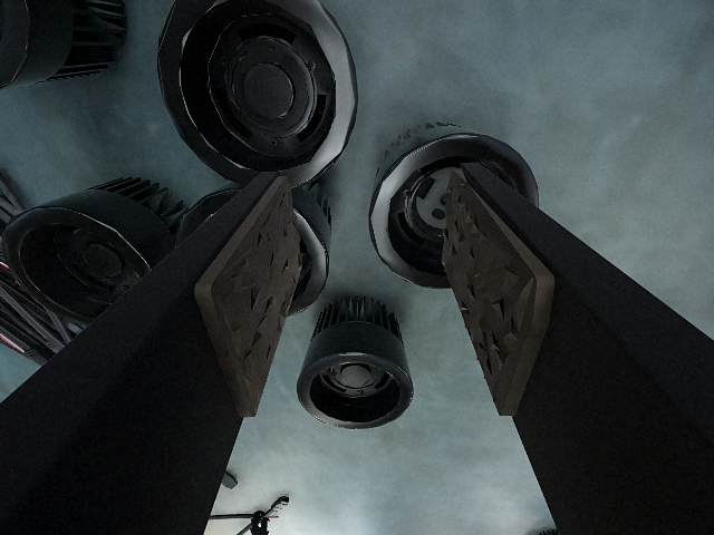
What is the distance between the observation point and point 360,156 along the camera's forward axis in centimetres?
16.1

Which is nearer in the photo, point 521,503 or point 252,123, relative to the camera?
point 252,123

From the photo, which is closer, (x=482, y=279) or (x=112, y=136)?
(x=482, y=279)

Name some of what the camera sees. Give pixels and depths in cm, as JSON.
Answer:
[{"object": "black cup housing", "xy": [343, 382], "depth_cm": 19.1}, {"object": "black cable", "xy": [18, 293], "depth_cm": 19.5}]

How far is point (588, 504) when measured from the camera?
0.03m

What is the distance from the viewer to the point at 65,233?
146mm

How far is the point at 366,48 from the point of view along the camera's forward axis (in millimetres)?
138

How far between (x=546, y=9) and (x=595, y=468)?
162 millimetres

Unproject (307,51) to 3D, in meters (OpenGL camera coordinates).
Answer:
(-0.016, 0.070, -0.109)

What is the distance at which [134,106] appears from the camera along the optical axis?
15.2 cm

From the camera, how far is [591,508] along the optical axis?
0.105 feet

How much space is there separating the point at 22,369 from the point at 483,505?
411 millimetres

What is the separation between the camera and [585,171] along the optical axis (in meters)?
0.16

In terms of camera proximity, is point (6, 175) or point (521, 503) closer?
point (6, 175)

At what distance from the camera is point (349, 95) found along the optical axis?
0.10 m

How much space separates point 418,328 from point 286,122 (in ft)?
0.48

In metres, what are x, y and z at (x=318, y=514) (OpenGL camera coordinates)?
(-0.040, -0.258, -0.353)

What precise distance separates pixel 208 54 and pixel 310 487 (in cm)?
35.3
